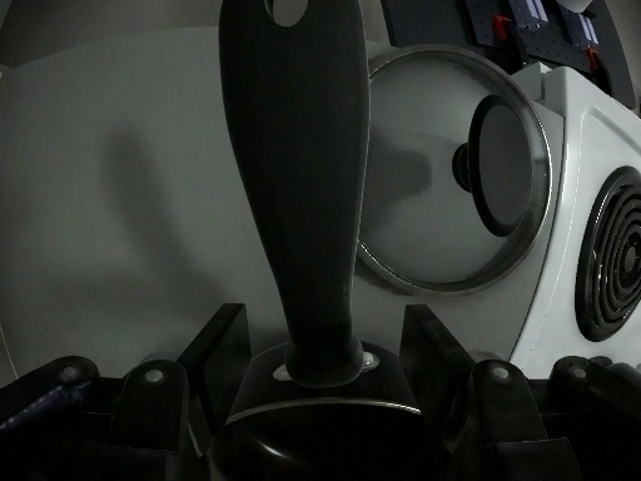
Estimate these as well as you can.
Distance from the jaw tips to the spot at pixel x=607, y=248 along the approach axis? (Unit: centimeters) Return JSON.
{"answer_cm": 7.4}

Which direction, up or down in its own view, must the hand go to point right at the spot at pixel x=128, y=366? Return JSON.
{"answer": "down"}

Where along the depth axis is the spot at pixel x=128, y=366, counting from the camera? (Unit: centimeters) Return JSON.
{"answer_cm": 18.3}

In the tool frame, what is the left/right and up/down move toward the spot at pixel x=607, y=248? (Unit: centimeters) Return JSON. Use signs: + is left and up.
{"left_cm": -25.5, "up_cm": 1.0}

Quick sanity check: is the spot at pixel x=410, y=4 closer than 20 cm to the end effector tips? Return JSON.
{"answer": false}

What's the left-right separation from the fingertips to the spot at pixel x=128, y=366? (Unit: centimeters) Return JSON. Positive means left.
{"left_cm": 16.2}

